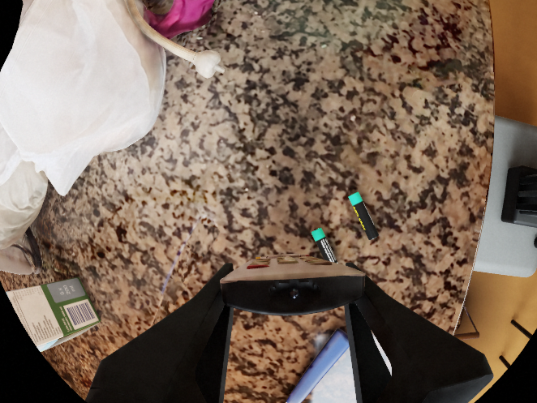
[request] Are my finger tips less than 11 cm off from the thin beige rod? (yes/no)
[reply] No
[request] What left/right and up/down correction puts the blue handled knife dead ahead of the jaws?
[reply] Right 3.7 cm, then down 18.5 cm
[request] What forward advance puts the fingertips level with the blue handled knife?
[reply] 5.4 cm
